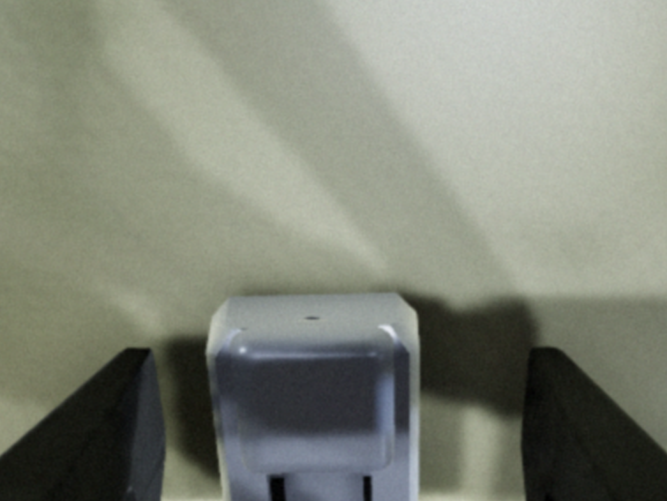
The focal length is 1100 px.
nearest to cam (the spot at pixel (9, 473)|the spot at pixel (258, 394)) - the spot at pixel (9, 473)
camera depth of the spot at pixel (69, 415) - 9.5cm
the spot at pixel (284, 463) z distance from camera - 11.2cm
